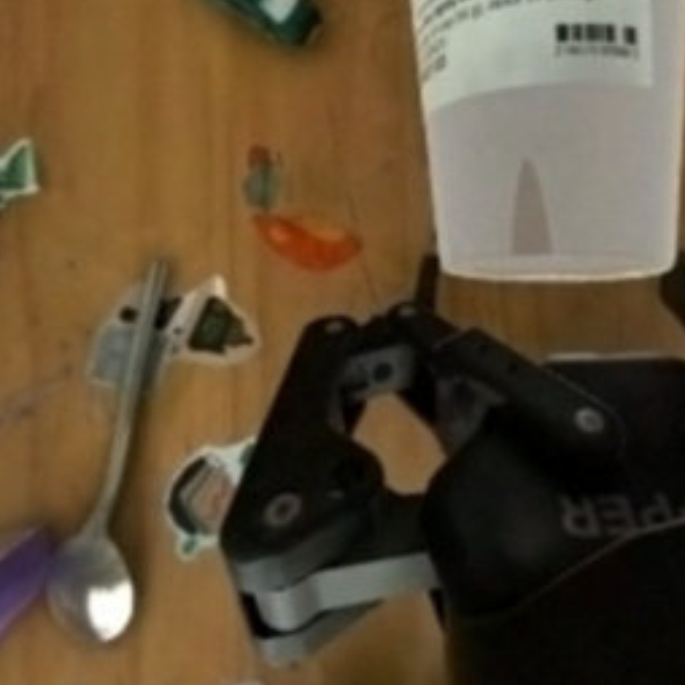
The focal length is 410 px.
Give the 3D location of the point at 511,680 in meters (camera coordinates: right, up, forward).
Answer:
(0.017, -0.029, 0.045)

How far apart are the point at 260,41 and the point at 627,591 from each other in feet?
0.806

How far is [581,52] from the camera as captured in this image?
0.077 metres

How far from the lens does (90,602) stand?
0.787ft

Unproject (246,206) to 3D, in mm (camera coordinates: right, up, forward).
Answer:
(-42, 71, 211)

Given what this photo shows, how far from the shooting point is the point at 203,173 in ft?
0.704

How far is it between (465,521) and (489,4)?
0.120 metres

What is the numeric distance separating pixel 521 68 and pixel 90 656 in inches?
11.45

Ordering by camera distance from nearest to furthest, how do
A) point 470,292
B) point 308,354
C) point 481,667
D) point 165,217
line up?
point 481,667 → point 308,354 → point 470,292 → point 165,217

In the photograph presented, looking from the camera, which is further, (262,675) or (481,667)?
(262,675)

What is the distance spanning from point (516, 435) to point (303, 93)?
0.629 feet

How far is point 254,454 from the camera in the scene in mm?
87

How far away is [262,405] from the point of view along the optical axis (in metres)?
0.224

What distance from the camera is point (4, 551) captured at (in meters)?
0.243

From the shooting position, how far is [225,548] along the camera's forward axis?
0.076 m

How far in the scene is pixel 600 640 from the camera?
0.038 metres

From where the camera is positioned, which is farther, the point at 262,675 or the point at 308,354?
the point at 262,675

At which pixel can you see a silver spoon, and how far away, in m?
[90, 581], 0.236 m
